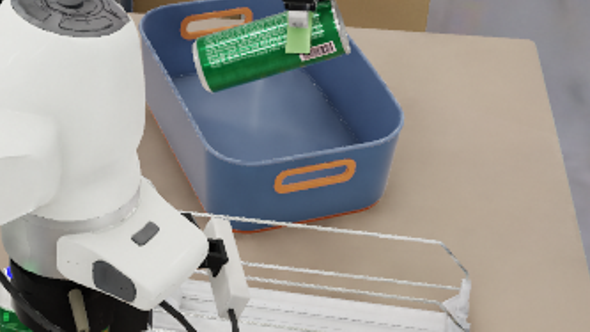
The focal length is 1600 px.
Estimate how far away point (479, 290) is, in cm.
145.7
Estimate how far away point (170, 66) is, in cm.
170.1
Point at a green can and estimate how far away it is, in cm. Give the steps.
Pixel: (217, 73)
Endpoints: (197, 67), (343, 25)
Apparent size = √((343 - 197)² + (67 - 25)²) = 152 px
Actual size ≈ 13.4 cm
Distance from the camera = focal length × actual size / apparent size = 1600 × 13.4 / 152 = 141.1 cm
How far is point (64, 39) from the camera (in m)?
0.894
